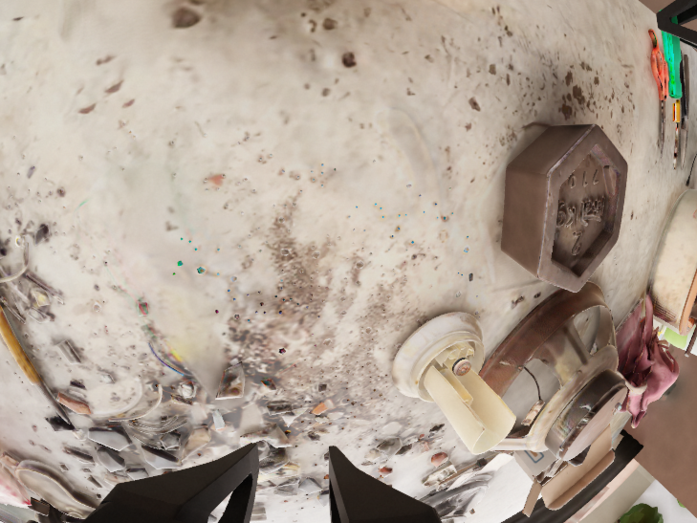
Report fingertip-to-cream plastic component seen at [429, 352] range.
Answer: 10.6 cm
sideways + vertical offset from gripper axis to the green handled screwdriver seen at [25, 360]
Answer: Left 17.1 cm, up 1.3 cm
Starting from the current fingertip position, how should the arm move in the gripper frame to reach the dark brown hexagonal weight?
Answer: Right 13.6 cm, up 9.4 cm, forward 3.7 cm
Which way and how far, horizontally and vertically, to line the fingers up with the point at [19, 415]?
Answer: Left 21.9 cm, down 4.8 cm
In 3D, how far are the fingertips from the point at [111, 189]?
Answer: 14.4 cm
My fingers vs the point at [202, 108]: how far apart, left to right?
Answer: Left 4.2 cm
Please report the distance between the lens and the green handled screwdriver seen at [25, 360].
Answer: 13.9 cm
